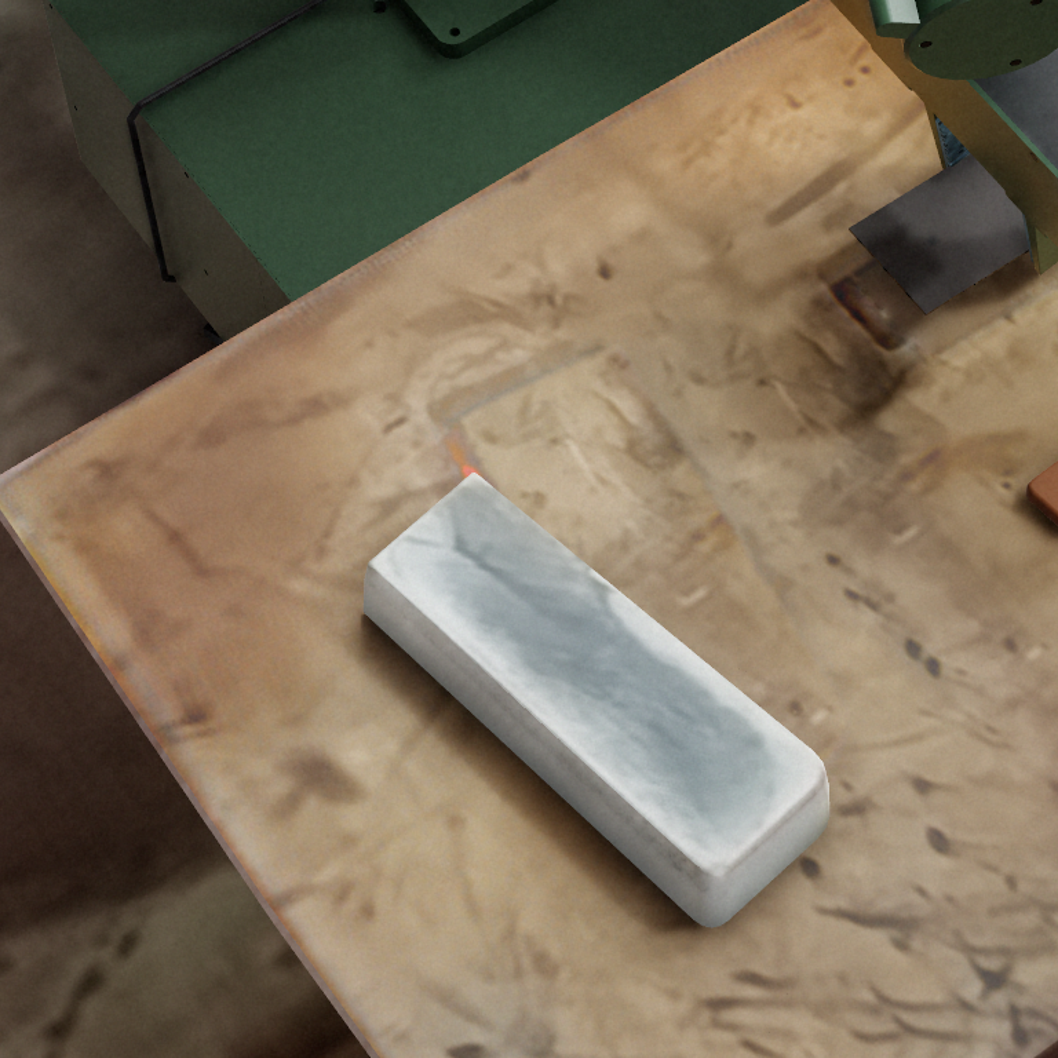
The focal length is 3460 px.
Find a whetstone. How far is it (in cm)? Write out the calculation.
Position in the image: (693, 824)
Edges: (416, 521), (786, 866)
Span in the image = √((786 − 416)² + (866 − 521)²) = 506 px
True span ≈ 18.6 cm
Depth = focal length × true span / span in the image = 3460 × 18.6 / 506 = 127.2 cm
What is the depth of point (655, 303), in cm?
135.2
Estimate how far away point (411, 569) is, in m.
1.262
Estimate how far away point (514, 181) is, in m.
1.383
